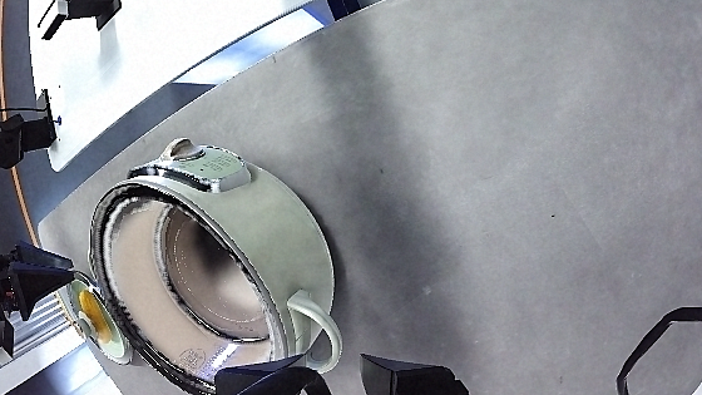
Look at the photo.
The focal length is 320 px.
Along the gripper's pointing direction, how far is the fingertip plane from the spot at pixel (282, 263) in inches?
Answer: 1.3
What would it take, sideways and vertically, for the arm to point at the spot at pixel (613, 317) in inches? Count left and down as positive.
Answer: (-13.2, 1.8)
Camera distance of the spot at pixel (613, 317) in inches?
Answer: 9.4
